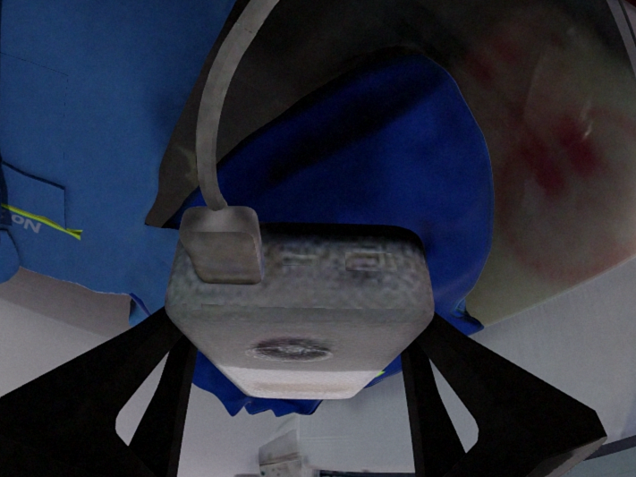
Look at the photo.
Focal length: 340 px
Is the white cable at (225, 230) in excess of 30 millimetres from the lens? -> yep
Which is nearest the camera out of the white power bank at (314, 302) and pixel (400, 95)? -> the white power bank at (314, 302)
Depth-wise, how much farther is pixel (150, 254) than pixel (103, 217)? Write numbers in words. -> forty-four millimetres
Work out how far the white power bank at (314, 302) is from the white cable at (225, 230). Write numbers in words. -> twenty-seven millimetres
